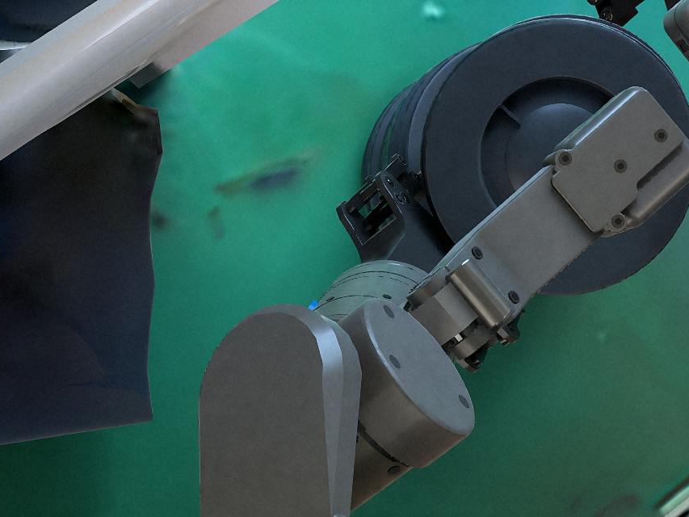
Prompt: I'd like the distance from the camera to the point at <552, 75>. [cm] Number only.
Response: 104.2

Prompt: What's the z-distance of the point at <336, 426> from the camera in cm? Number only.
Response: 81.3

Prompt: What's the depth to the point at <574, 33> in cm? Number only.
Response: 104.0

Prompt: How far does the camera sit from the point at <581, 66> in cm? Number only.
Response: 104.1

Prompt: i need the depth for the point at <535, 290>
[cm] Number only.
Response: 94.1

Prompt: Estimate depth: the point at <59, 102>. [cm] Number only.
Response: 101.0

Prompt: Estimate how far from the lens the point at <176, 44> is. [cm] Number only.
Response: 114.1

